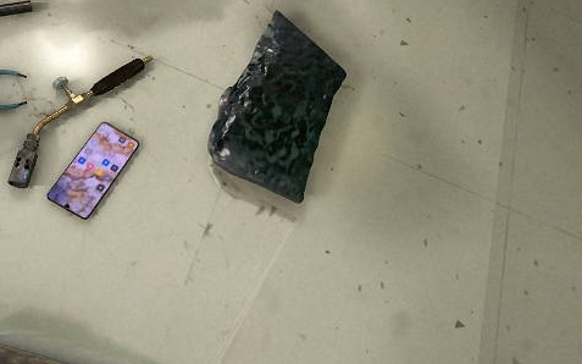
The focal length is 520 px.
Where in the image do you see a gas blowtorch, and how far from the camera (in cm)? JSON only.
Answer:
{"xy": [26, 174], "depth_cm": 79.6}

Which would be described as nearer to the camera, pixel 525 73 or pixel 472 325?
pixel 472 325

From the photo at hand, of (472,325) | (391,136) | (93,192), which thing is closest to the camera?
(93,192)

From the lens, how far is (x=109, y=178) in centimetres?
85.5

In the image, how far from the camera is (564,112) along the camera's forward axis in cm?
127.1

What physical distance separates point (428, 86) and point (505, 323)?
1.677 feet

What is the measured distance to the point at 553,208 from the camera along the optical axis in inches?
45.72

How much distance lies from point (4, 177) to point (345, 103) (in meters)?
0.647

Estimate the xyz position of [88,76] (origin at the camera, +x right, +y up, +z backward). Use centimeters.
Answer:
(-36.2, 18.9, -91.1)

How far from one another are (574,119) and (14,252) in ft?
4.037

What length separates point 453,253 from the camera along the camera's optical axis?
103.9cm

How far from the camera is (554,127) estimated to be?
49.00 inches

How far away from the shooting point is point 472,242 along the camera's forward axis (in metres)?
1.063

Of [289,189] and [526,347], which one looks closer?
[289,189]

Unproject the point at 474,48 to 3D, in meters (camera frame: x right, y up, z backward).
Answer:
(0.430, 0.315, -1.247)

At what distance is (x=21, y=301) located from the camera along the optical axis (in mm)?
762

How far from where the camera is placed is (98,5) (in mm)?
962

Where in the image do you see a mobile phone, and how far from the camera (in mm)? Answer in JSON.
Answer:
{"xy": [105, 149], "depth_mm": 869}

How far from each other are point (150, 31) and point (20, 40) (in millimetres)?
230
